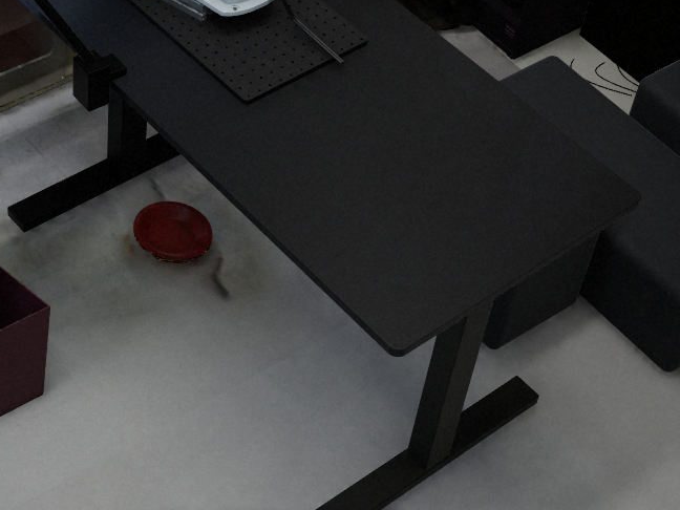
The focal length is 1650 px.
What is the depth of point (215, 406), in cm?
338.3
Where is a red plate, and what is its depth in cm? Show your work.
Location: (170, 235)
Edges: (134, 230), (211, 230)
Apparent size = 211 - 134 = 77 px
Actual size ≈ 17.4 cm
Depth = focal length · actual size / apparent size = 1650 · 17.4 / 77 = 372.9 cm
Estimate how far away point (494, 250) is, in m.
2.785
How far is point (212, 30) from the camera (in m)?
3.090
